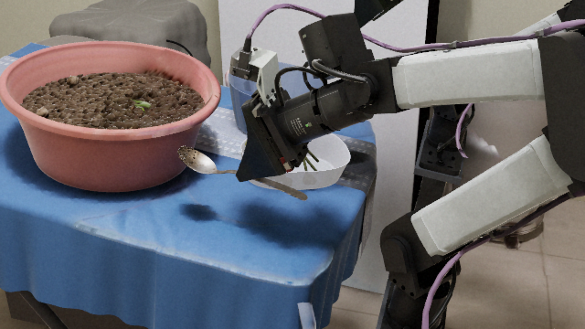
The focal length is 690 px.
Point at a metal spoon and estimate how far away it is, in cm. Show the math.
Location: (196, 157)
Endpoints: (177, 151), (222, 173)
Apparent span = sqrt((222 - 177)^2 + (173 - 151)^2) = 50 px
True span ≈ 6.7 cm
Depth = focal length * true span / apparent span = 690 * 6.7 / 50 = 92.5 cm
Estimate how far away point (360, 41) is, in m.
0.80
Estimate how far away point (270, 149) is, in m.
0.85
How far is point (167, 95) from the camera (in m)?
1.12
